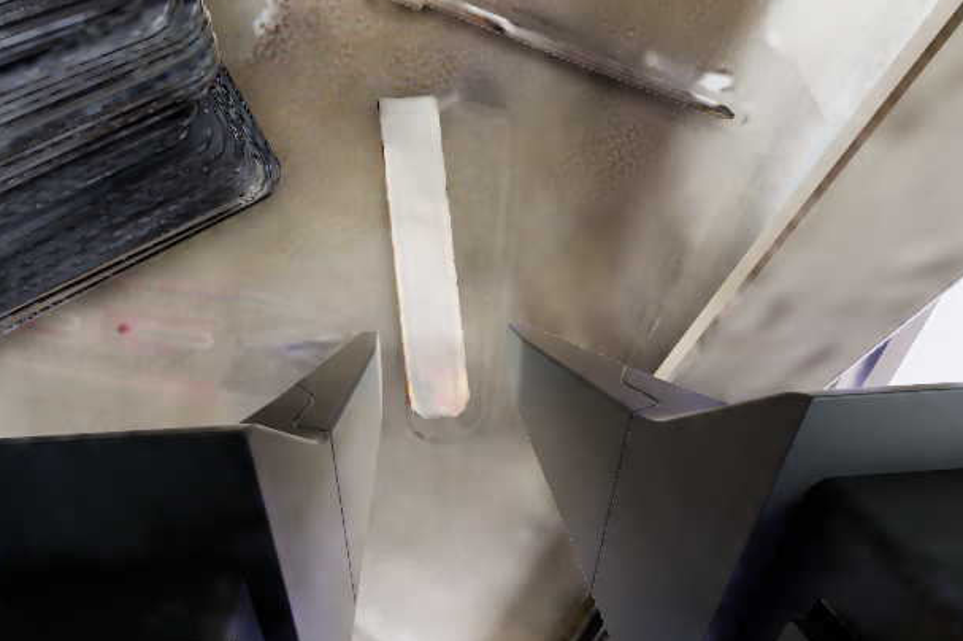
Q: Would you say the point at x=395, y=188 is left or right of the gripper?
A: Left.
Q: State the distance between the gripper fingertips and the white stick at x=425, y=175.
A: Approximately 5.6 cm.
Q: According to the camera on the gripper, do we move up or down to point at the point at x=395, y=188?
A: Up.
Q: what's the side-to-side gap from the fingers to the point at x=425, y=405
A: Left 0.3 cm.
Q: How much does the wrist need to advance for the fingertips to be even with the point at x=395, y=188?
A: Approximately 4.2 cm.
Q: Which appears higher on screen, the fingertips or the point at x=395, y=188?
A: The point at x=395, y=188.
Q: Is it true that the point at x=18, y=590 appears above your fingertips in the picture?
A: No.
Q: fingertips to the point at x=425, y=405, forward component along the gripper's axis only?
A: Approximately 1.1 cm.
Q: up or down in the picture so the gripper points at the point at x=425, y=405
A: Down.
